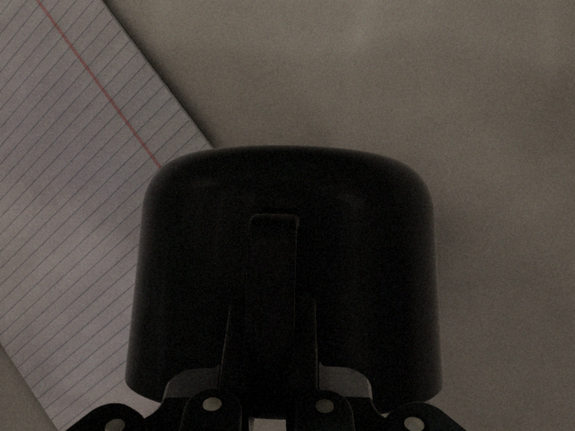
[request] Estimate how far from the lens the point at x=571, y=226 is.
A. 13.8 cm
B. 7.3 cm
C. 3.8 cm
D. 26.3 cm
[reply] D
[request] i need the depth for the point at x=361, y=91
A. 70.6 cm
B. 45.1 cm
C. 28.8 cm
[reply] C
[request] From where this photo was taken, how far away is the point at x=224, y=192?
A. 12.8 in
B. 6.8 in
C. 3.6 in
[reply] B
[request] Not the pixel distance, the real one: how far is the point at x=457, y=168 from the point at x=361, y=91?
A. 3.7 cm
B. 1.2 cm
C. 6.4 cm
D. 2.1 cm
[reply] C
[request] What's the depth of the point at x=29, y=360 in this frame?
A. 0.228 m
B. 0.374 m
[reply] B
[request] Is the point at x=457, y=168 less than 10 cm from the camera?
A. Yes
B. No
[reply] B
